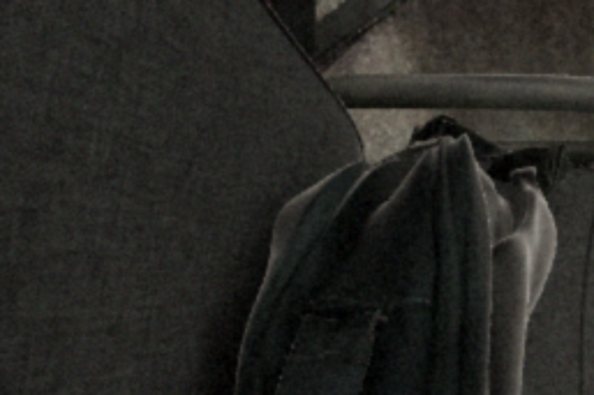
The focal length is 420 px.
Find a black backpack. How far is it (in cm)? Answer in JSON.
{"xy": [370, 301], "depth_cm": 16.6}
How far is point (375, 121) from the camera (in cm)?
101.5
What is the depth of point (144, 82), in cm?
15.8
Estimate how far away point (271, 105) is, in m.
0.242
